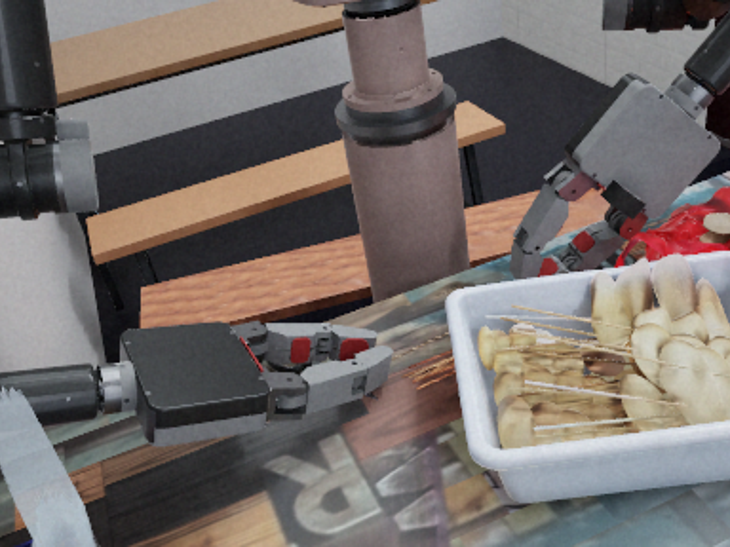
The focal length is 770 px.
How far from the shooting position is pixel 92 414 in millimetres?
690

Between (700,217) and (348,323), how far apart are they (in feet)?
1.574

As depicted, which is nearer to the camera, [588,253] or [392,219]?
[588,253]

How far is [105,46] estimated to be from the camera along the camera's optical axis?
2.212m

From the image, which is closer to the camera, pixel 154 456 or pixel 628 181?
pixel 154 456

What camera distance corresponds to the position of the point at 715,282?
79.0 cm

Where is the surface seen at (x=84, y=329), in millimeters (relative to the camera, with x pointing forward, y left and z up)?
(1942, 703, -141)

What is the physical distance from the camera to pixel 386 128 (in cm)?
97.4

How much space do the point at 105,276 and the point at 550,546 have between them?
1869 millimetres

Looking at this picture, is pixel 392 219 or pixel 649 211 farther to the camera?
pixel 392 219

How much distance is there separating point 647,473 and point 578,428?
0.220 feet

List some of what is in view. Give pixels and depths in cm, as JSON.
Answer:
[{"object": "filled skewer", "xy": [706, 388], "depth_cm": 67.4}]

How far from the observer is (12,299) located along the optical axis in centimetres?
125.7

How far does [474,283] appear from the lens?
96.9 cm

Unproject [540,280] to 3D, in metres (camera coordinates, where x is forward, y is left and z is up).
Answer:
(0.795, -0.182, -0.007)

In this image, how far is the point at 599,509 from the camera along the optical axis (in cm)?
66.5

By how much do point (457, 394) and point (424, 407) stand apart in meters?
0.038

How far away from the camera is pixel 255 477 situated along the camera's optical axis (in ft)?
2.490
